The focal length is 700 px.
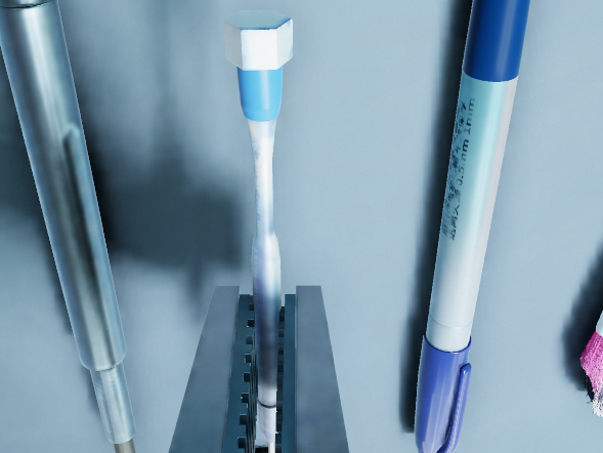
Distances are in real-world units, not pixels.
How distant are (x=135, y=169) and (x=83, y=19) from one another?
32 mm

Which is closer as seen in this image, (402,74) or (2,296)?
(402,74)

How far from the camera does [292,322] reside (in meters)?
0.123

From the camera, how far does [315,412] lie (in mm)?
105

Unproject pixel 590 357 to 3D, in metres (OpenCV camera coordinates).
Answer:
(0.067, 0.030, 0.164)

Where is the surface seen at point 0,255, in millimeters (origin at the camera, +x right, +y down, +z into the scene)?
(-68, 7, 158)

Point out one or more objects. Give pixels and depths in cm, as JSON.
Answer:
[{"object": "blue cylinder", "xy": [441, 383], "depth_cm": 16.5}, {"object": "grey precision screwdriver", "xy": [80, 247], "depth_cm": 14.3}]

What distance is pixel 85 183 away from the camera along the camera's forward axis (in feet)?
0.450

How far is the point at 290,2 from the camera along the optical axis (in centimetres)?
12.6

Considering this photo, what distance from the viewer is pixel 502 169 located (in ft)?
0.477

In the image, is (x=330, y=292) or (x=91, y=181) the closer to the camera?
(x=91, y=181)

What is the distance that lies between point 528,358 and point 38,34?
0.439ft

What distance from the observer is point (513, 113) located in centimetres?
13.8

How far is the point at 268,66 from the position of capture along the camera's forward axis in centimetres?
9.8

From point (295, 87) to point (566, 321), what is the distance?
0.290 feet

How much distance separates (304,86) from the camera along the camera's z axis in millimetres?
135
